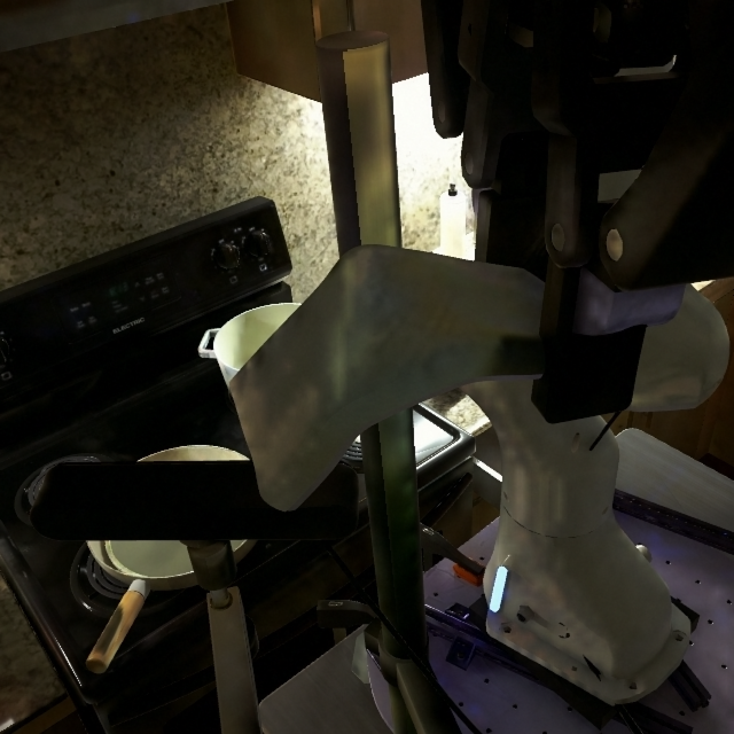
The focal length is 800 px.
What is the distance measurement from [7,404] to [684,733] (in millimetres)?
1227

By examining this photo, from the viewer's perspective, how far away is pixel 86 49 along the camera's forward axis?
54.17 inches

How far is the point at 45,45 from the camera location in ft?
4.367

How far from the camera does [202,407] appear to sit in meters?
1.569

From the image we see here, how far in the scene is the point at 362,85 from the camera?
0.972ft

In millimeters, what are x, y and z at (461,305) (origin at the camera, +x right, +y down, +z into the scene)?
(20, -13, 171)

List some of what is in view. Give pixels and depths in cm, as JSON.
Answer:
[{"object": "soap bottle", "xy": [451, 210], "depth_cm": 199.9}, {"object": "pan", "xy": [101, 647], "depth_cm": 104.3}, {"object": "cloth", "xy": [294, 384], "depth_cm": 18.5}]

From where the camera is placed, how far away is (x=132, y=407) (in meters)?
1.583

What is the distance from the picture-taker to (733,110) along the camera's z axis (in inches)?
3.91

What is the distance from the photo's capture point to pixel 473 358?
163 mm

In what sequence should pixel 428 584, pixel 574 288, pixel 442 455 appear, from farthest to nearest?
pixel 442 455 → pixel 428 584 → pixel 574 288

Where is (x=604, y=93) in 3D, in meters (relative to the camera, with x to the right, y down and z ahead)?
(0.040, -0.046, 0.133)

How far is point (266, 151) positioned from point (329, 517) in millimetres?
1399

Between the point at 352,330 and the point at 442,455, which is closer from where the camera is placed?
the point at 352,330

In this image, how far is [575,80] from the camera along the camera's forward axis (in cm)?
13.1

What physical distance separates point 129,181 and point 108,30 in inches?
10.65

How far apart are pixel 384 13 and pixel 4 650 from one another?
47.37 inches

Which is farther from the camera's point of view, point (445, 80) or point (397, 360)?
point (445, 80)
